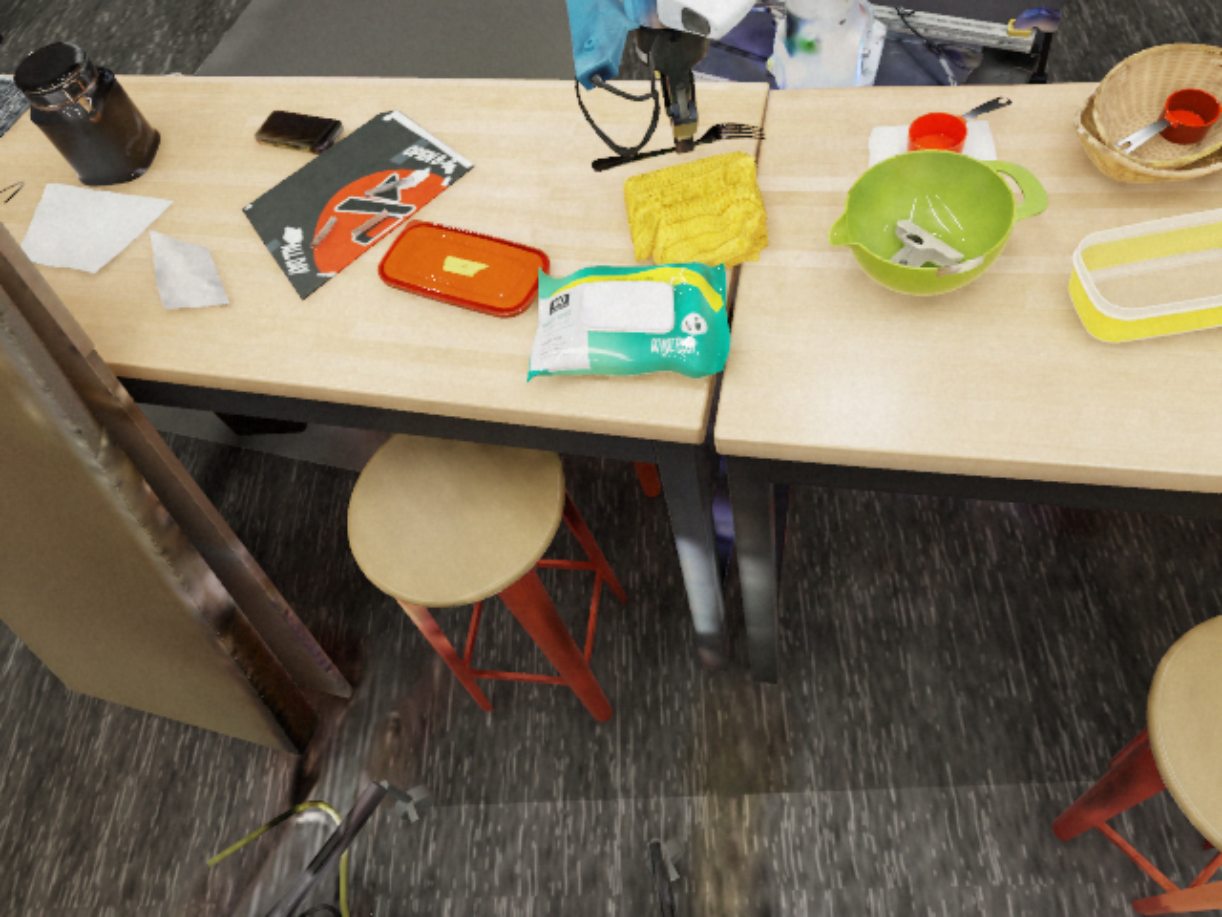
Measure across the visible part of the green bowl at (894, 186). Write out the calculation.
Actual size ~ 19.5 cm
Edge pixels: (870, 277), (983, 160)
Size in the image = sqrt((983 - 870)**2 + (277 - 160)**2) = 163 px
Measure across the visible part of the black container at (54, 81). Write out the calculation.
Actual size ~ 13.3 cm
Edge pixels: (51, 141), (122, 86)
Size in the image = sqrt((122 - 51)**2 + (141 - 86)**2) = 90 px
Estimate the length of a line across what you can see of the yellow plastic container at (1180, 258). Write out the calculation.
Actual size ~ 12.7 cm
Edge pixels: (1140, 223), (1159, 335)
Size in the image = sqrt((1159 - 1140)**2 + (335 - 223)**2) = 114 px
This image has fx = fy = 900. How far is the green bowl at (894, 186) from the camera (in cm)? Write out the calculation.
Depth = focal length * actual size / size in the image = 900 * 19.5 / 163 = 107.7 cm
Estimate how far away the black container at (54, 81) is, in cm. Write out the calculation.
Depth = focal length * actual size / size in the image = 900 * 13.3 / 90 = 133.0 cm
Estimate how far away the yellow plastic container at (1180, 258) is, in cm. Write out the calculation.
Depth = focal length * actual size / size in the image = 900 * 12.7 / 114 = 100.3 cm
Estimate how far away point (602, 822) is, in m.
1.76
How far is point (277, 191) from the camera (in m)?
1.35
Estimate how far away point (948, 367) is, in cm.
102.3
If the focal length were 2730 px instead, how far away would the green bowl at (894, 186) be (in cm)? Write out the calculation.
Depth = focal length * actual size / size in the image = 2730 * 19.5 / 163 = 326.6 cm
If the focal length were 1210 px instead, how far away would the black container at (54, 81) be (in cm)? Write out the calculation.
Depth = focal length * actual size / size in the image = 1210 * 13.3 / 90 = 178.8 cm
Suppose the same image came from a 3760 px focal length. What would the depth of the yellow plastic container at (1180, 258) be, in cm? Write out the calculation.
Depth = focal length * actual size / size in the image = 3760 * 12.7 / 114 = 418.9 cm
